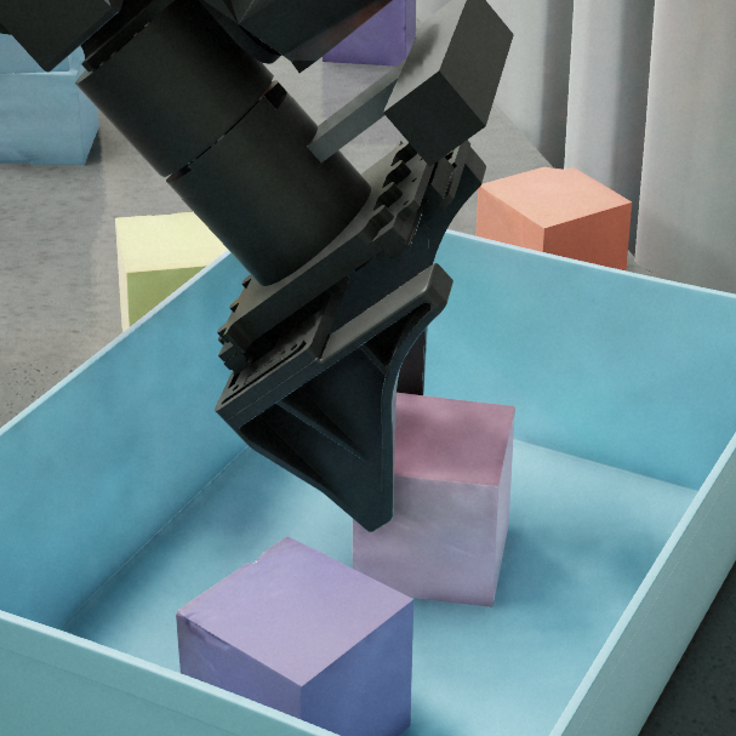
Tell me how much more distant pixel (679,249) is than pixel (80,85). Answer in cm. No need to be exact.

32 cm

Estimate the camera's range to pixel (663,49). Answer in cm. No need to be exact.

92 cm

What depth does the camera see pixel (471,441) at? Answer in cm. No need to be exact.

72 cm

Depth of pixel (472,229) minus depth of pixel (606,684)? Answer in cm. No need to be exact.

46 cm

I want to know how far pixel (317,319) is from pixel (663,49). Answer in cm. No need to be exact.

35 cm

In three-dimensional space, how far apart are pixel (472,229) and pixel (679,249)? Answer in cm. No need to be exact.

13 cm

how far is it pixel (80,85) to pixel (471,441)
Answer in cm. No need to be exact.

21 cm

